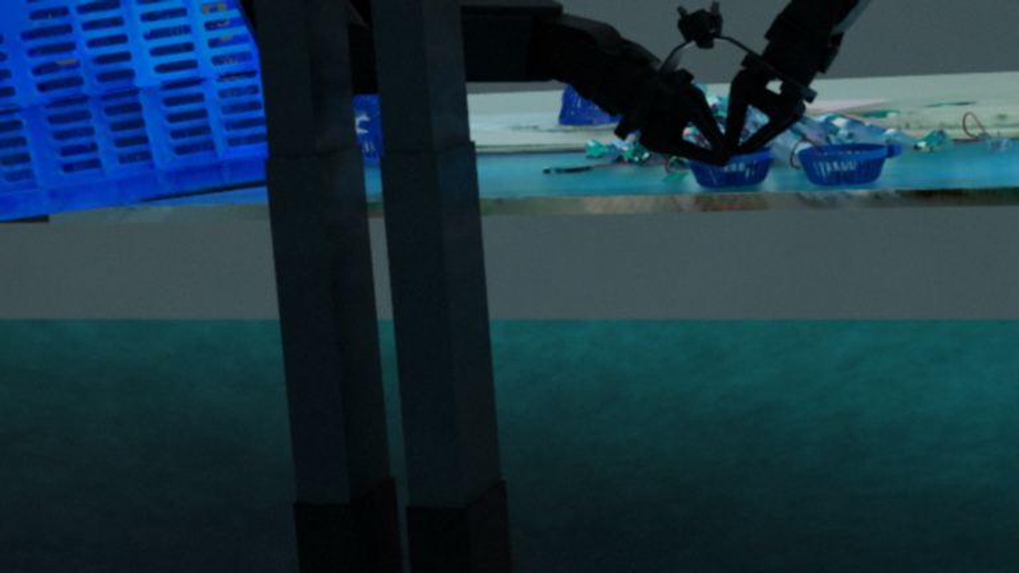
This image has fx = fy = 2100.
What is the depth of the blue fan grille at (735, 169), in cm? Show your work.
Real span ≈ 7.5 cm
Edge pixels: (695, 176), (770, 163)
Apparent span = sqrt((770 - 695)^2 + (176 - 163)^2) = 76 px
Depth = focal length * real span / apparent span = 2100 * 7.5 / 76 = 207.2 cm
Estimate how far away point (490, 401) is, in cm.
161.0
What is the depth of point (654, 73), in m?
2.07
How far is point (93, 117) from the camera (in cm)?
227.6
